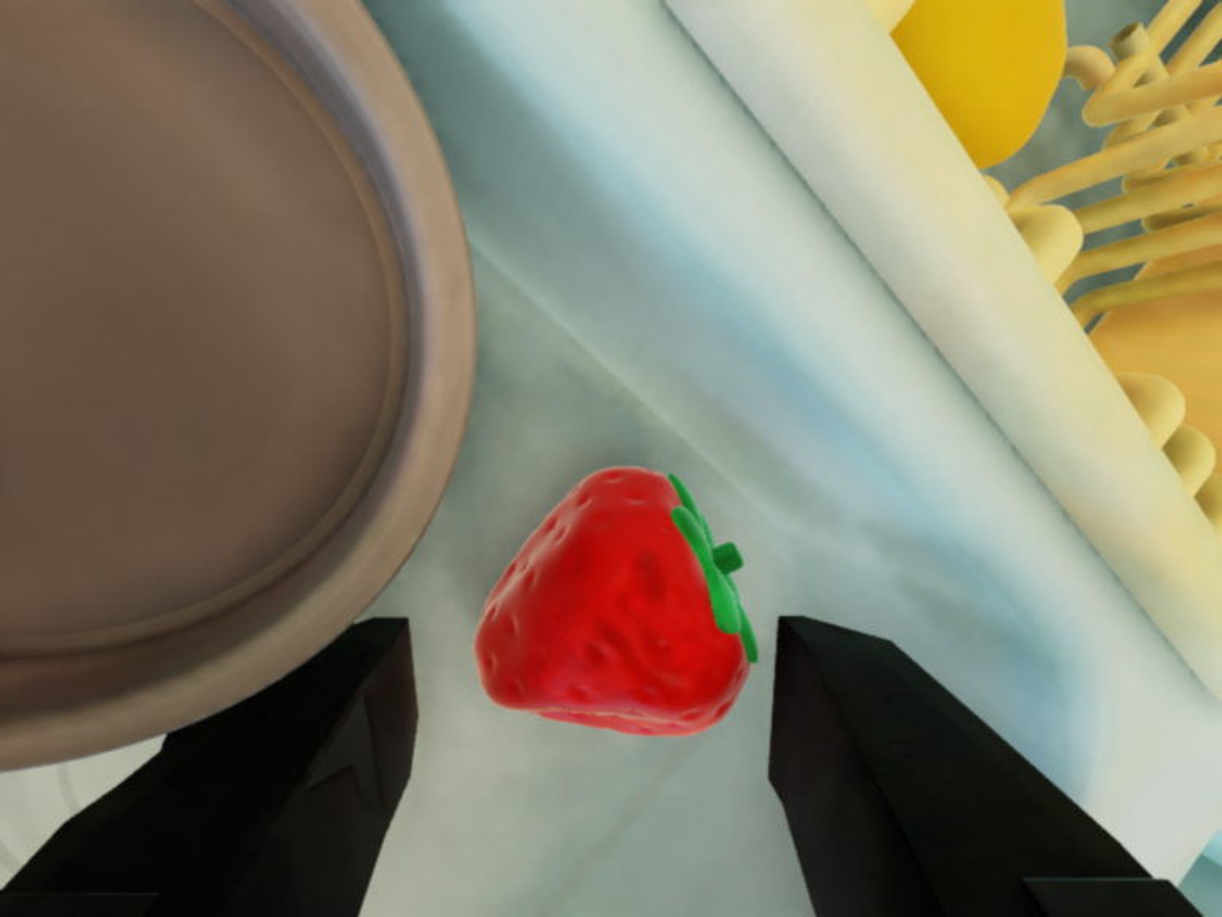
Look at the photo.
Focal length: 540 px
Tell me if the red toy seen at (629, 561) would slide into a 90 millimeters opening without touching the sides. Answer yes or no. Yes
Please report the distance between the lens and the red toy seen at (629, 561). 68 millimeters
